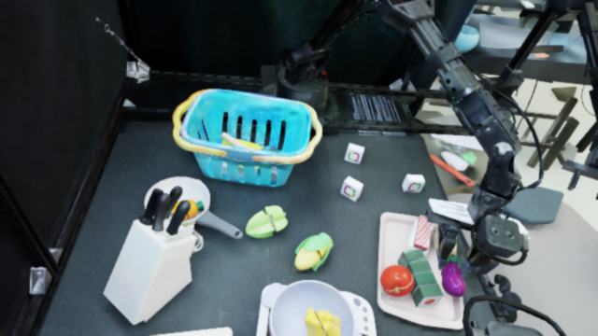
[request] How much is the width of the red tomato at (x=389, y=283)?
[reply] 5.0 centimetres.
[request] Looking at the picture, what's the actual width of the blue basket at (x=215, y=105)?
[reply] 26.9 centimetres.
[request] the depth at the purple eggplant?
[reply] 61.8 centimetres.
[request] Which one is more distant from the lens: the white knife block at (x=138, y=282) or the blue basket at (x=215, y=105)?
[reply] The blue basket.
